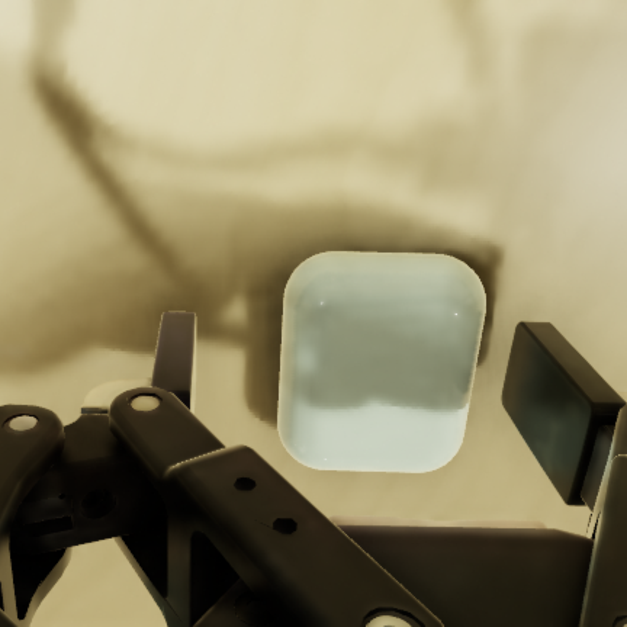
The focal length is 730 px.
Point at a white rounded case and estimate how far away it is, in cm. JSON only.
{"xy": [367, 328], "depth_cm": 15.2}
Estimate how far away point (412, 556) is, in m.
0.090
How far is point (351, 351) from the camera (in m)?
0.154
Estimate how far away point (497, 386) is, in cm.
18.1
